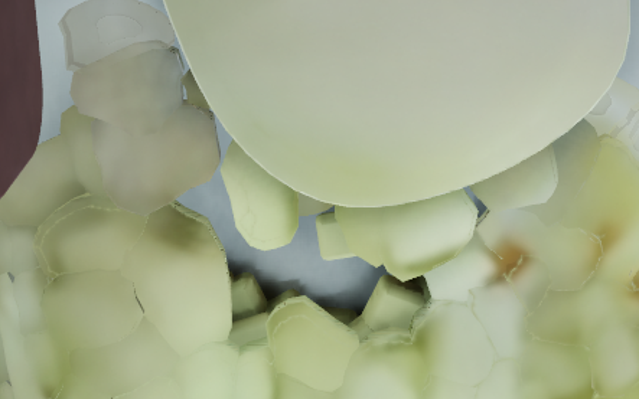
Can you tell if pixel x=12, y=81 is closer to the camera than pixel x=525, y=6?
[A] No [B] Yes
[B]
Check whether the distance from the camera to pixel x=561, y=300 is below 10cm.
[A] Yes [B] No
[B]
How far away does pixel x=271, y=343 sit from the point where this was shot?
[A] 19.7cm [B] 131.3cm [C] 69.8cm [D] 37.1cm
[A]
Not the pixel distance, the real one: how far is pixel x=561, y=300 from pixel x=576, y=319?
0.4cm.
